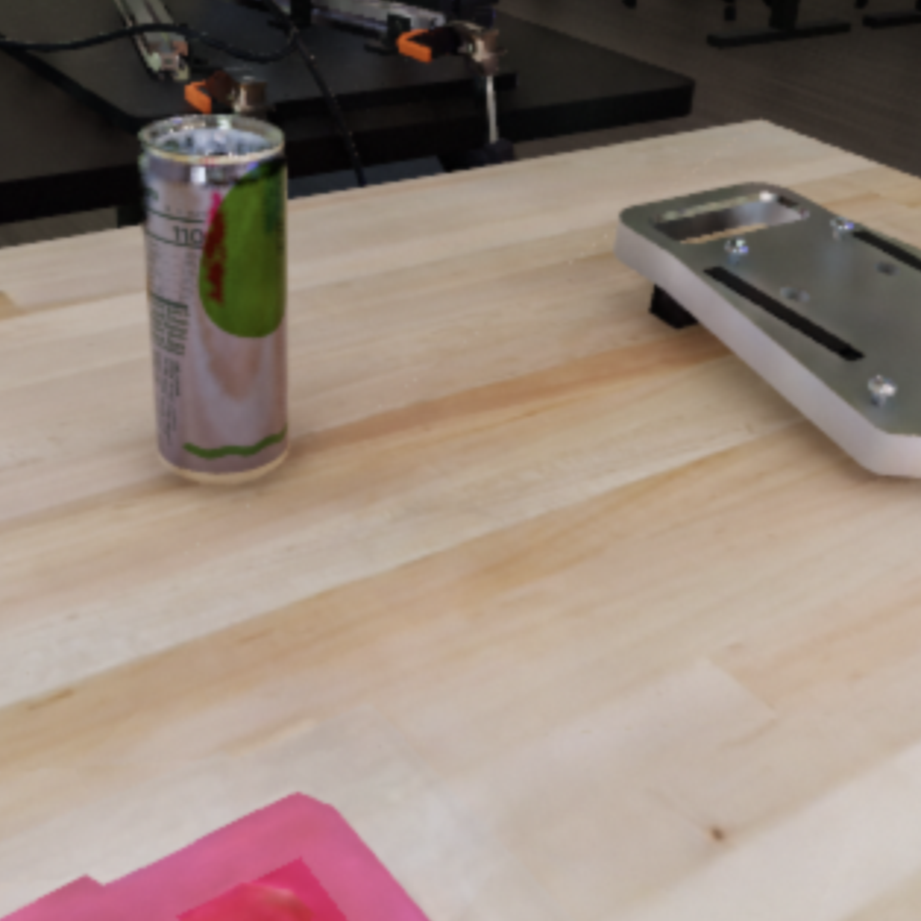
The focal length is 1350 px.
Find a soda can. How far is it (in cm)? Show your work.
Location: (224, 259)
Edge pixels: (211, 114), (216, 483)
Apparent size = sqrt((216 - 211)^2 + (483 - 114)^2) = 369 px
Real size ≈ 14.0 cm
Distance = focal length * real size / apparent size = 1350 * 14.0 / 369 = 51.2 cm
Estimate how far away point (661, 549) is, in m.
0.52
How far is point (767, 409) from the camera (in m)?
0.62
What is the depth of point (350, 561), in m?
0.49
